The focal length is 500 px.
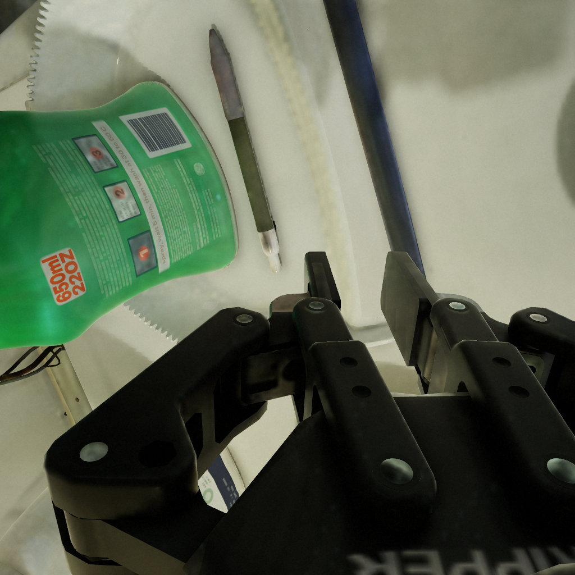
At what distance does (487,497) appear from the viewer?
77mm

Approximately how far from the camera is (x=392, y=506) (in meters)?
0.068

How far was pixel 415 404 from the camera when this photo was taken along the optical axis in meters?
0.096

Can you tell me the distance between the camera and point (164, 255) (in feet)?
0.898

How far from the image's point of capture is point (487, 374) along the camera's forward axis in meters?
0.094

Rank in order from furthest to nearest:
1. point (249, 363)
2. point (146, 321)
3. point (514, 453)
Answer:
point (146, 321)
point (249, 363)
point (514, 453)

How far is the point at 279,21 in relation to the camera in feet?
0.820

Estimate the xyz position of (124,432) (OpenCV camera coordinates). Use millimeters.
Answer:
(-27, 24, 84)

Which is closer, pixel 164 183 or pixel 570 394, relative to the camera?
pixel 570 394

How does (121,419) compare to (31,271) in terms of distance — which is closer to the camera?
(121,419)

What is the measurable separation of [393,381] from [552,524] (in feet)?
0.820

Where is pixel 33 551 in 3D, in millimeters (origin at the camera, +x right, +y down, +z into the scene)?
(-151, 158, 299)

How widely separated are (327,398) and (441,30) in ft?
0.685

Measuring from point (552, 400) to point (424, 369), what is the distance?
0.107 ft

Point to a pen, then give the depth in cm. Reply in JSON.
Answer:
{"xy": [263, 226], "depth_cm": 30.3}

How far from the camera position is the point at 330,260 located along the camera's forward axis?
30.1 cm

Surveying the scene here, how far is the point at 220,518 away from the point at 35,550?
0.946 feet

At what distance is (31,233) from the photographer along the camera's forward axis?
0.211 metres
